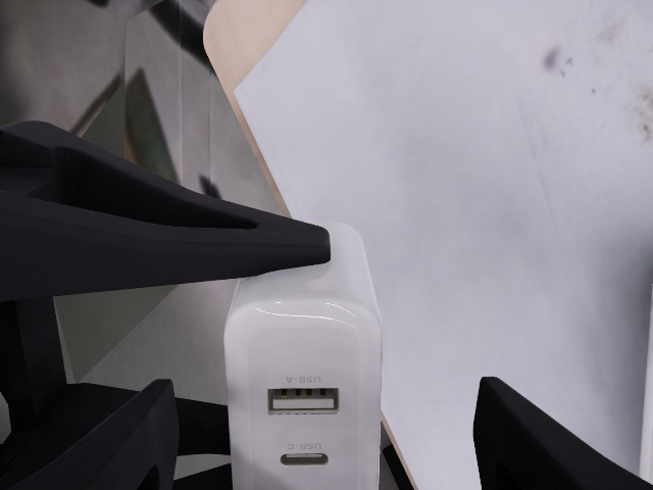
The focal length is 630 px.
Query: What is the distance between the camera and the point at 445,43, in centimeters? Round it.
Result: ~28 centimeters.
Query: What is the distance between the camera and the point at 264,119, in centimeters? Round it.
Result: ~35 centimeters.
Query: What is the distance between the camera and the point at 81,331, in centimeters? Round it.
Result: ~166 centimeters.
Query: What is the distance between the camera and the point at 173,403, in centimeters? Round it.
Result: ~11 centimeters.
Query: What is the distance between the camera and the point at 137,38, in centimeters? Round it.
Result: ~148 centimeters.
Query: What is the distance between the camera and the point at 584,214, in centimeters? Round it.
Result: ~24 centimeters.
